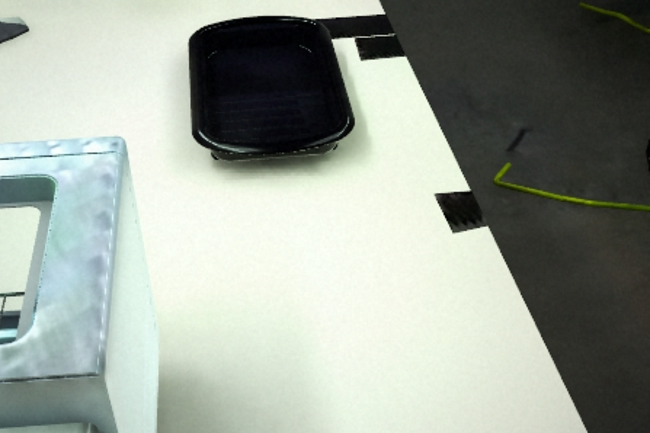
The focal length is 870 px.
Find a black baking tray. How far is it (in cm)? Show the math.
Position in the image: (266, 103)
Endpoints: (190, 92), (342, 81)
Size in the image = sqrt((342 - 190)**2 + (92 - 81)**2) = 152 px
Physical size ~ 15.1 cm
Depth = focal length * physical size / size in the image = 870 * 15.1 / 152 = 86.4 cm
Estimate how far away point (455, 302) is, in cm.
67.7
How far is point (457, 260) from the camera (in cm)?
71.2
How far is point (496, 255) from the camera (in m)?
0.72
